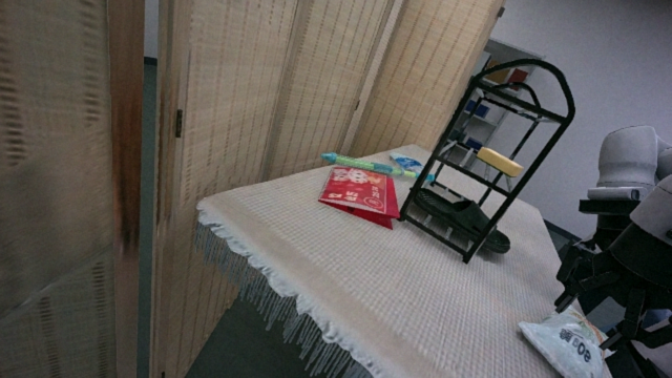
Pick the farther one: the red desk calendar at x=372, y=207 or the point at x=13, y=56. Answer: red desk calendar at x=372, y=207
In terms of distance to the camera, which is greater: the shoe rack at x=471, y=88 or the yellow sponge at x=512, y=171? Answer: yellow sponge
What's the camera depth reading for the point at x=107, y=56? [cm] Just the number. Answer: 32
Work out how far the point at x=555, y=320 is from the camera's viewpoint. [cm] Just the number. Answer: 51
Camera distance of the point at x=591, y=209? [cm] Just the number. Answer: 58
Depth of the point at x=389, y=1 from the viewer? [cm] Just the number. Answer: 103
